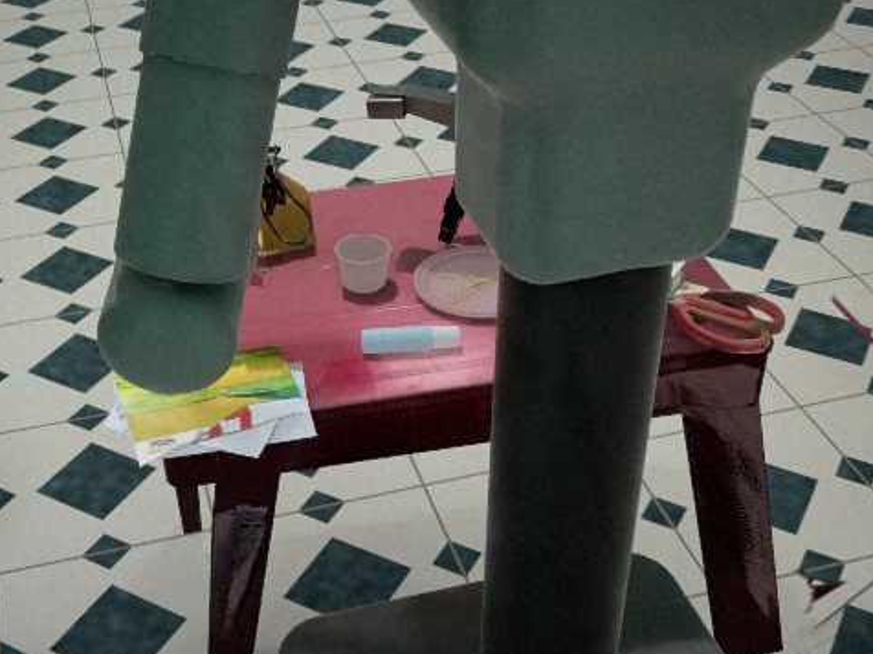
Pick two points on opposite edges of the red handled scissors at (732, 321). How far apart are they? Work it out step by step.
Real size ≈ 11.2 cm
Edge pixels: (678, 321), (784, 321)
Apparent size = 784 - 678 = 106 px
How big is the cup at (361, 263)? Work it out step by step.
Real size ≈ 5.5 cm
Edge pixels: (339, 263), (386, 263)
Apparent size = 386 - 339 = 47 px
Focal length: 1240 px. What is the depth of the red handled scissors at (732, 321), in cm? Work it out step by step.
Distance = focal length · real size / apparent size = 1240 · 11.2 / 106 = 131.0 cm
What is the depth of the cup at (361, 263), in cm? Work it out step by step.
Distance = focal length · real size / apparent size = 1240 · 5.5 / 47 = 145.1 cm
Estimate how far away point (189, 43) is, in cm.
70.0
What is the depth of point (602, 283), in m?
0.878
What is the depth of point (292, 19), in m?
0.727
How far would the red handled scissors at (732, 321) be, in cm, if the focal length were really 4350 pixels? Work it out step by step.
Distance = focal length · real size / apparent size = 4350 · 11.2 / 106 = 459.6 cm
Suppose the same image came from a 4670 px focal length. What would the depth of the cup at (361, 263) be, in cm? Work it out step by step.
Distance = focal length · real size / apparent size = 4670 · 5.5 / 47 = 546.5 cm
